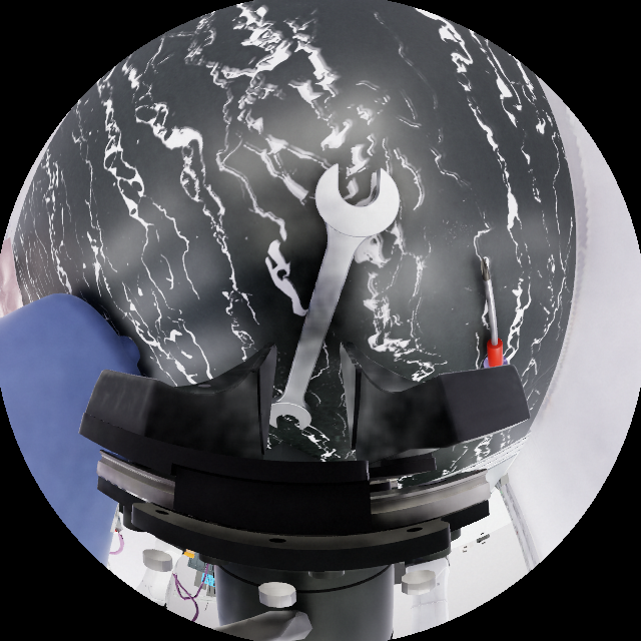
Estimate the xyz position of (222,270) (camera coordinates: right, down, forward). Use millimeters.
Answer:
(-65, -33, 139)

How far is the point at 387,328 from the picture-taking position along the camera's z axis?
0.517ft

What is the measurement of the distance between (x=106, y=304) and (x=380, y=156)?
0.856ft

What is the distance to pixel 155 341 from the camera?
166 mm

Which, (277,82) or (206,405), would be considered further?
(277,82)

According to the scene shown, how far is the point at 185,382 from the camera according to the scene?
186 mm

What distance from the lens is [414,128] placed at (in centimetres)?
9.5

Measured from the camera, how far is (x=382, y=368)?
0.10 meters

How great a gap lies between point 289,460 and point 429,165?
0.934 ft

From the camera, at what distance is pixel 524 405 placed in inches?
1.09

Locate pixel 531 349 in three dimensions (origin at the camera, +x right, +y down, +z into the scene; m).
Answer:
(0.231, 0.031, 0.169)

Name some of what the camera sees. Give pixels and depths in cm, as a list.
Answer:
- silver wrench [348,228]: 11.8 cm

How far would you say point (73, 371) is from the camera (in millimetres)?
86

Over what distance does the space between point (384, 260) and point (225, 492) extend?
0.457ft

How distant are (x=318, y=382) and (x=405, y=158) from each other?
0.573 feet

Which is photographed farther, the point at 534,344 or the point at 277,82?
the point at 534,344

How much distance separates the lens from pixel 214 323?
0.16 metres

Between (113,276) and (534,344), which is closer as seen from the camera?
(113,276)
